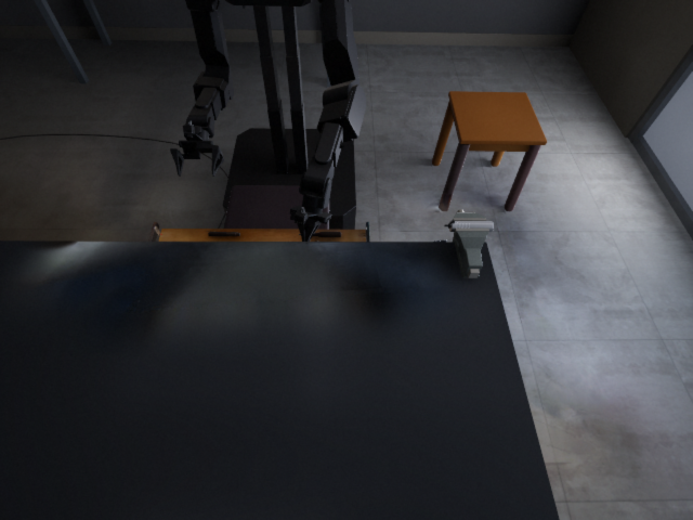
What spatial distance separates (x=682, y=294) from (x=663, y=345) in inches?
13.04

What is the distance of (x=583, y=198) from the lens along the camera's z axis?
2.25 metres

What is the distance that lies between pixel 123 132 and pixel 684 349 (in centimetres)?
314.0

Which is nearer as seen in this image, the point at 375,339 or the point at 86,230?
the point at 375,339

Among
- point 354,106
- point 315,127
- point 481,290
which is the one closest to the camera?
point 481,290

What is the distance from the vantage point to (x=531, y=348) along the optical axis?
1743 mm

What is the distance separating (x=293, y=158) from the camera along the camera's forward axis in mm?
2016

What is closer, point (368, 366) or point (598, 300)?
point (368, 366)

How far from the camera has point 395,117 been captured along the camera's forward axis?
2.63m

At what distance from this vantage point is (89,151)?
2.38 metres

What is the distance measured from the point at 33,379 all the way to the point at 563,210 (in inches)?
91.81

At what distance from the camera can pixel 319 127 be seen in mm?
1165

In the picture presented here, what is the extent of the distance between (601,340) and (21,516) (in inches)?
78.24

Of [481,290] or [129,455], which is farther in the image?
[481,290]

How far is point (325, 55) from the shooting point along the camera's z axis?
1.21 m

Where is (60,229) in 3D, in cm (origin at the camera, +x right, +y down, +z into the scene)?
(-144.6, -15.6, 204.8)

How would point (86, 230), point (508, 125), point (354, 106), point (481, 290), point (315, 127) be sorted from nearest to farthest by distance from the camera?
point (481, 290) → point (354, 106) → point (508, 125) → point (86, 230) → point (315, 127)

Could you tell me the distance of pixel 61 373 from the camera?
0.82 metres

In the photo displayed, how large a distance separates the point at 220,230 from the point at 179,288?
302mm

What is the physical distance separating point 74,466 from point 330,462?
46.0 centimetres

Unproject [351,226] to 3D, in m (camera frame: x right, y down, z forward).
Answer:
(0.023, -0.158, 1.945)

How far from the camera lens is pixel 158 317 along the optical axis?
2.940 feet

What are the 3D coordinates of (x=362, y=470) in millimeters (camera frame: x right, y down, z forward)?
(28, 381, 734)
